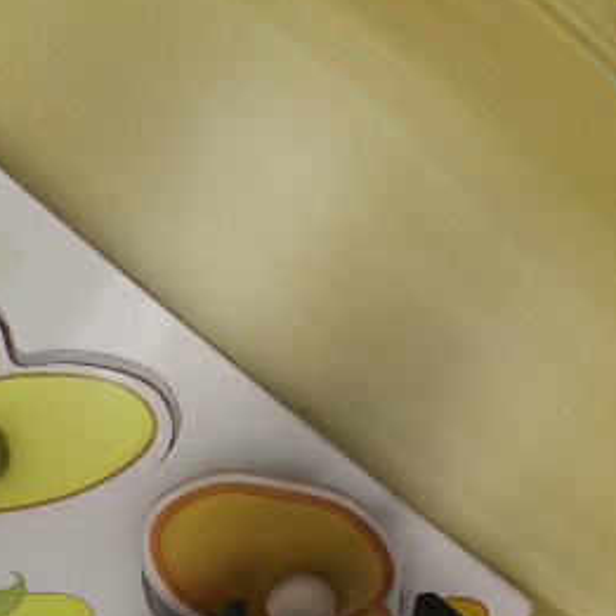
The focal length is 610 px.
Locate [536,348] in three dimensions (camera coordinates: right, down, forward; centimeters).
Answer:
(5.3, 0.9, 13.5)

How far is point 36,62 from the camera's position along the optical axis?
0.401ft

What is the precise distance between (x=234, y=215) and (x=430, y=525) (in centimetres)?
7.9

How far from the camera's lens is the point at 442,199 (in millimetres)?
132

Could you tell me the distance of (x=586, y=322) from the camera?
137mm

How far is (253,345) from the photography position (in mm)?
128

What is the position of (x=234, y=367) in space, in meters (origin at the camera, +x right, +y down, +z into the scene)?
(-0.015, 0.012, 0.121)

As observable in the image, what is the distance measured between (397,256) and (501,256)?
0.081 feet

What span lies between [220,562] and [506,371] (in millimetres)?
75

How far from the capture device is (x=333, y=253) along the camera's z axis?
0.426 ft

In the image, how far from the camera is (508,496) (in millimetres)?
135

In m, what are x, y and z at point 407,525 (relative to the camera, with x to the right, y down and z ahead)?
(0.022, 0.046, 0.125)

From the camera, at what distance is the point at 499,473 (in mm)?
135

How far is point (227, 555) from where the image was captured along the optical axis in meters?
0.117

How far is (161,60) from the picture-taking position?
0.125 metres
